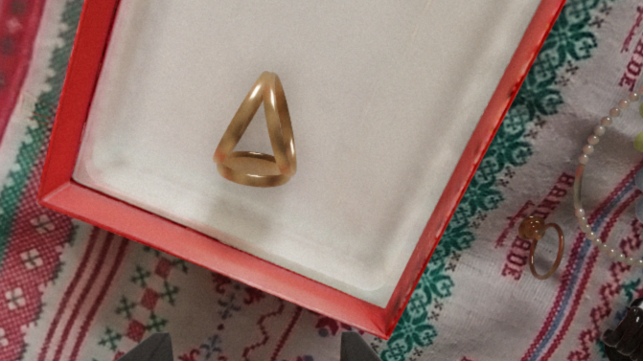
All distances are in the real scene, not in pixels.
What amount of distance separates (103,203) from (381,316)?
78 mm

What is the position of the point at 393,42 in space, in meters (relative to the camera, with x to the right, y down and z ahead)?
(0.018, -0.035, 0.159)

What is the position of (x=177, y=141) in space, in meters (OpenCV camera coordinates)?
(-0.039, -0.011, 0.171)

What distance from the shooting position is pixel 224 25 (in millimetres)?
160

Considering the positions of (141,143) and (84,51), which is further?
(141,143)

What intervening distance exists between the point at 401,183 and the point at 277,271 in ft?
0.13

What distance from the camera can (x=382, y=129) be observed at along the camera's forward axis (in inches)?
6.55

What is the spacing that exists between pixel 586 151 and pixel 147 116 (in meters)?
0.13

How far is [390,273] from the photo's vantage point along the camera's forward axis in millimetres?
167

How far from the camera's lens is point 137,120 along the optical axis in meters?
0.17

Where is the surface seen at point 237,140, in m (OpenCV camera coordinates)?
(-0.022, -0.011, 0.165)

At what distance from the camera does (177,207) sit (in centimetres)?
16.8

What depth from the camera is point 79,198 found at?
15.9 centimetres

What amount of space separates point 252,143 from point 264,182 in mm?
25

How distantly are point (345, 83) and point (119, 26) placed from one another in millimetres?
57

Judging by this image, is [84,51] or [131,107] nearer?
[84,51]

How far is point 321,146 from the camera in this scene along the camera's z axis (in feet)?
0.55

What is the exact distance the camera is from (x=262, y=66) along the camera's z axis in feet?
0.54

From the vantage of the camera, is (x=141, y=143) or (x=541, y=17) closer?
(x=541, y=17)

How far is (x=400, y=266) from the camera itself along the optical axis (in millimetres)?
165

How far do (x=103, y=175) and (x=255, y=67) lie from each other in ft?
0.16
